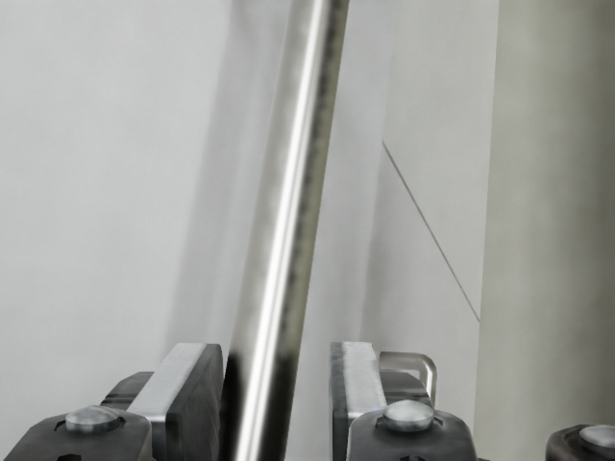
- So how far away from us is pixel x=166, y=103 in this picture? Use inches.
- It's roughly 6.5 in from the lens.
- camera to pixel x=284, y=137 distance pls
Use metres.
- 0.137 m from the camera.
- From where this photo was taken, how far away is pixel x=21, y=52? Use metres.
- Close to 0.126 m.
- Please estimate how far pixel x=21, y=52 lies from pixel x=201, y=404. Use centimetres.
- About 6.0 cm.
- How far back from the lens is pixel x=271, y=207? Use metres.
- I'd say 0.133 m.
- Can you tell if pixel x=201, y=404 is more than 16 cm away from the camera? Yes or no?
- no
